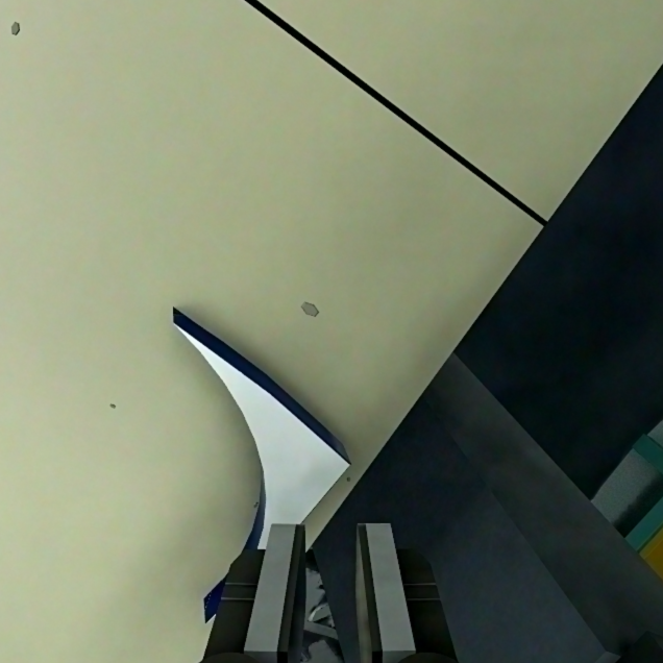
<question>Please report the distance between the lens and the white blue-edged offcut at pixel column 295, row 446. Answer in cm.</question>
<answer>15.2 centimetres.</answer>
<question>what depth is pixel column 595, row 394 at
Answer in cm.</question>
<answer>126.7 centimetres.</answer>
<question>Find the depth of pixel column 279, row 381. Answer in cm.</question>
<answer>15.5 centimetres.</answer>
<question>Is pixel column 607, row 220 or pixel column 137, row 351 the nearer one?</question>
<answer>Pixel column 137, row 351.</answer>
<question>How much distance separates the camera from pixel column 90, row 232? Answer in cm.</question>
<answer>13.1 centimetres.</answer>
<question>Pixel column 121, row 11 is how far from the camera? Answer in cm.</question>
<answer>11.7 centimetres.</answer>
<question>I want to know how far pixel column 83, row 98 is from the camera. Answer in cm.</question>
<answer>12.1 centimetres.</answer>
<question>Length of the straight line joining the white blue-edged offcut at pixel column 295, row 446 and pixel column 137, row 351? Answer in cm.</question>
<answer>4.4 centimetres.</answer>
